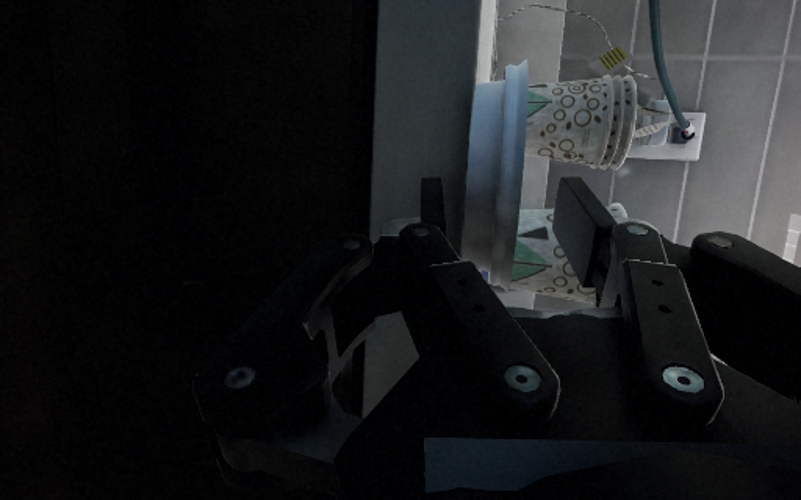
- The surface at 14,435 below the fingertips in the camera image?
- Yes.
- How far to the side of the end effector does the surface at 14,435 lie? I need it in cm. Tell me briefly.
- Looks like 24.6 centimetres to the left.
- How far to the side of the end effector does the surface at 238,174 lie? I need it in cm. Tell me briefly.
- Looks like 10.5 centimetres to the left.
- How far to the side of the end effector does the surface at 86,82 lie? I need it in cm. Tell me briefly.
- Looks like 17.5 centimetres to the left.
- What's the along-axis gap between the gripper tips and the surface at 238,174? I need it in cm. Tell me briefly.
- Roughly 3.2 centimetres ahead of the tips.
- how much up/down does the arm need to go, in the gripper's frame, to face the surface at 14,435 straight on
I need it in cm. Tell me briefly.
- Move 14.7 centimetres down.
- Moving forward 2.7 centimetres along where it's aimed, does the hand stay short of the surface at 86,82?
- Yes.
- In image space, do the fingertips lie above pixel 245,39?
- No.
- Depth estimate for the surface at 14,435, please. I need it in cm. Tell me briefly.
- I'd estimate 25.6 centimetres.
